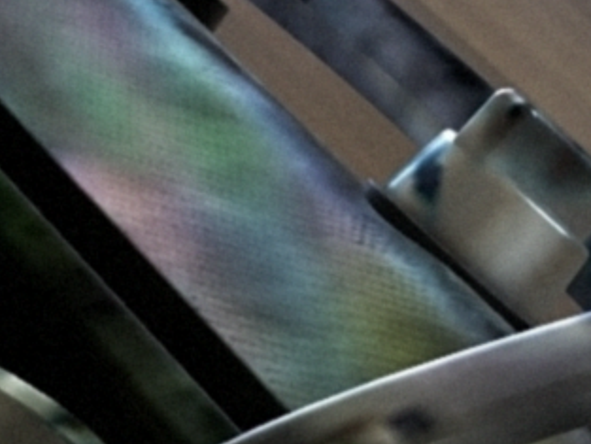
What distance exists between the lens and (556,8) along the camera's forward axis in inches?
105.21

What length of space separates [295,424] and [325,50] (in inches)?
16.72

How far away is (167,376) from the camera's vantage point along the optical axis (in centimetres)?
84.5

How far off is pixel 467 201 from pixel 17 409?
186mm

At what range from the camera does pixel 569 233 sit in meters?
0.910

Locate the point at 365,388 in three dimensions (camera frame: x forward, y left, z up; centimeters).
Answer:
(72.9, -1.1, -2.7)

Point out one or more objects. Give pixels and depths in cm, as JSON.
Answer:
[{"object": "black stove cooktop", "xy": [51, 293], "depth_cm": 86.8}]

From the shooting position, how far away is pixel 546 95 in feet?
8.524

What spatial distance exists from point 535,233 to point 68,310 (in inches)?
3.94

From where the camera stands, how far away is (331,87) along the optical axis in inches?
102.93

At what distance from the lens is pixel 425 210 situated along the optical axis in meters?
0.906

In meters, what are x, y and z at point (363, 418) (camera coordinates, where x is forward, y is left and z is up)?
(0.722, -0.011, -0.031)

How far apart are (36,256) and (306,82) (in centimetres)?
174.5

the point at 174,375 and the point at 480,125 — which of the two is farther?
the point at 480,125

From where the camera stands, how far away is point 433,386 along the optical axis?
2.384ft

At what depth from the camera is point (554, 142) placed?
0.912 meters
